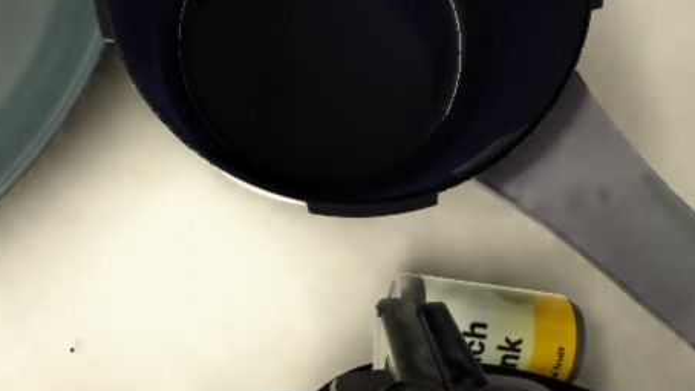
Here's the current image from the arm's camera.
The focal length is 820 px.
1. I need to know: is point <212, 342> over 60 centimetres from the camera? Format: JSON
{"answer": false}
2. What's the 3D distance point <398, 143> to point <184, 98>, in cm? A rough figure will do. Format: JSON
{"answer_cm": 7}
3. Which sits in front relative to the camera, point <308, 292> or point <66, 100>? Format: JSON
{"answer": "point <66, 100>"}
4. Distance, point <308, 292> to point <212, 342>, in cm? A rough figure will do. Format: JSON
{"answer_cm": 3}
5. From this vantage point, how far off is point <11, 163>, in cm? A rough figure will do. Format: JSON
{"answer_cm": 23}
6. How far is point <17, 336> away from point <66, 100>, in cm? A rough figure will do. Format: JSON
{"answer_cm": 8}
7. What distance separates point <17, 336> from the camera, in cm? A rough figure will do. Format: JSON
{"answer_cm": 25}
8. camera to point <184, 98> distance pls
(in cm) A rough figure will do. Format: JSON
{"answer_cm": 26}
